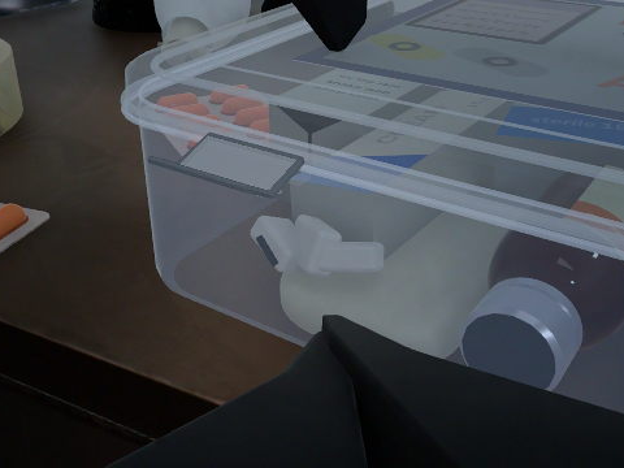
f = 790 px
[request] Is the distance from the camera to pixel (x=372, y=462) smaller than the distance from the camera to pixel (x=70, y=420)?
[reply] Yep
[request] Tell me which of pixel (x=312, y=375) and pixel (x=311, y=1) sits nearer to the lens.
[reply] Pixel (x=312, y=375)
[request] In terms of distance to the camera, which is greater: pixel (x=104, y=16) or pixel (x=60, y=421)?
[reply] Pixel (x=104, y=16)
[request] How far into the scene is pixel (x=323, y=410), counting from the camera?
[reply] 6.6 centimeters
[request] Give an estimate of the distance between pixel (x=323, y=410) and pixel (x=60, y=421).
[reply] 14.7 centimeters
